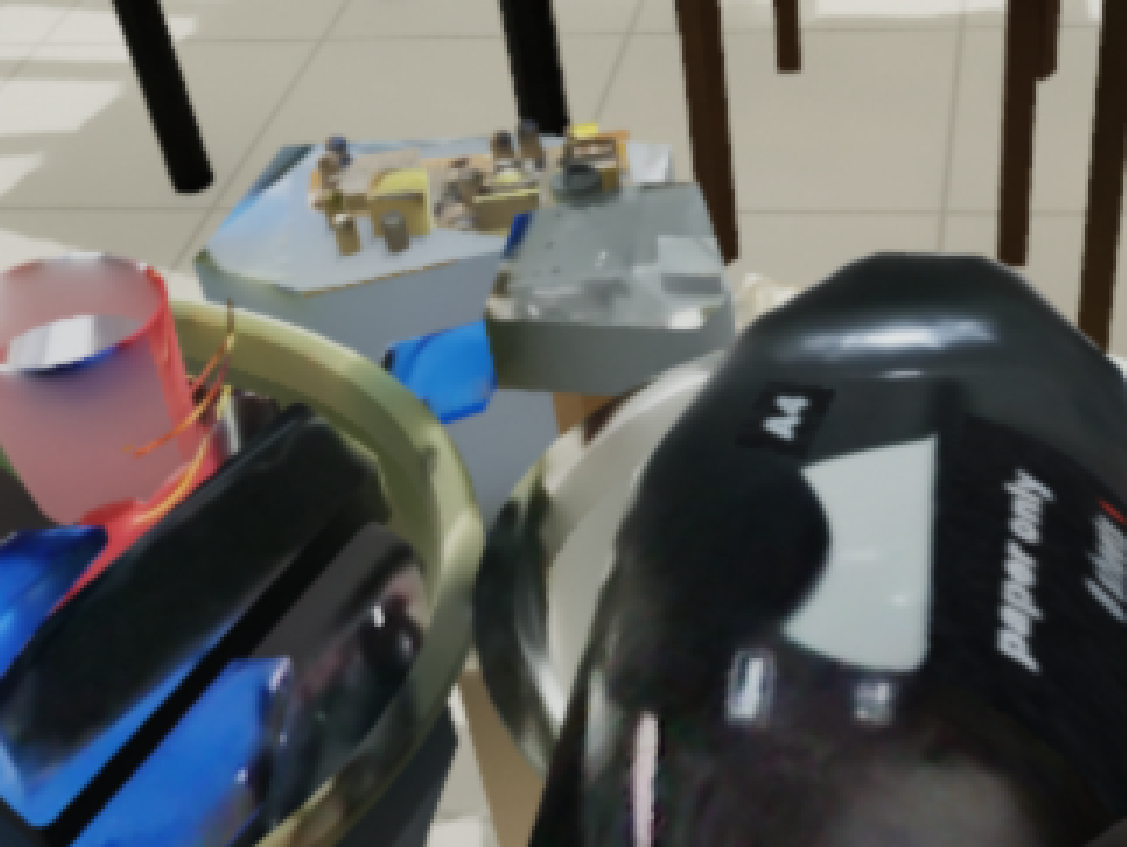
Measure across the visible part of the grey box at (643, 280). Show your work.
Physical size ≈ 11.0 cm
Edge pixels: (493, 280), (730, 280)
Size in pixels = 730 − 493 = 237 px
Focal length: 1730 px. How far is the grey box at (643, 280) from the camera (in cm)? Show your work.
Depth = focal length × physical size ÷ size in pixels = 1730 × 11.0 ÷ 237 = 80.3 cm
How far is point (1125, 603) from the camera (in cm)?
55.3
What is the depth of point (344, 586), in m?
0.74
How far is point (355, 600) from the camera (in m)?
0.74
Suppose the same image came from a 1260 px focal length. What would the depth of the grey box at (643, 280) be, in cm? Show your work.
Depth = focal length × physical size ÷ size in pixels = 1260 × 11.0 ÷ 237 = 58.5 cm
